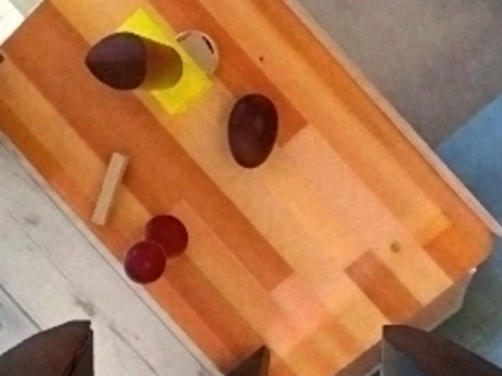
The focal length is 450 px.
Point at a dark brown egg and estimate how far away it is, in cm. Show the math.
Pixel: (256, 119)
Opposite edges: (252, 93), (252, 167)
Apparent size = 167 − 93 = 74 px
Actual size ≈ 5.5 cm
Distance from the camera = focal length × actual size / apparent size = 450 × 5.5 / 74 = 33.4 cm
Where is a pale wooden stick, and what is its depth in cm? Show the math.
Pixel: (99, 212)
Opposite edges: (98, 224), (122, 151)
Apparent size = √((122 − 98)² + (224 − 151)²) = 77 px
Actual size ≈ 6.4 cm
Distance from the camera = focal length × actual size / apparent size = 450 × 6.4 / 77 = 37.4 cm
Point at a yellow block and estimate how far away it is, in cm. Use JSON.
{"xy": [199, 83], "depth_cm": 26.6}
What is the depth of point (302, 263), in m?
0.374
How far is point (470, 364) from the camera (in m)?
0.072
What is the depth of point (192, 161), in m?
0.375
